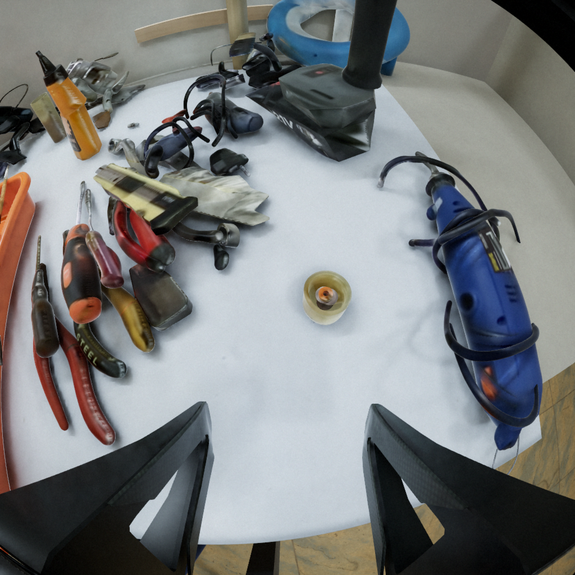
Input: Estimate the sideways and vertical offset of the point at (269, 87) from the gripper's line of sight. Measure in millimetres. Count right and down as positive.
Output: -19, -196
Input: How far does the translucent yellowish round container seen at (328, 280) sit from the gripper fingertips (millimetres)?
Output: 111
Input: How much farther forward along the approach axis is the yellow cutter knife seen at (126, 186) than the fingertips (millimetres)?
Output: 140
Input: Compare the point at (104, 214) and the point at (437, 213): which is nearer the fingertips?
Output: point at (437, 213)
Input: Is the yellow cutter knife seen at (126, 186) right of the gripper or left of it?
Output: left
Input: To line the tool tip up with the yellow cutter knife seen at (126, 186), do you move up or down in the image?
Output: up
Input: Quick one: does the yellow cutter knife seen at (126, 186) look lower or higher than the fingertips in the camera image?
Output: higher
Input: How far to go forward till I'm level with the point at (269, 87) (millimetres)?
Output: 223
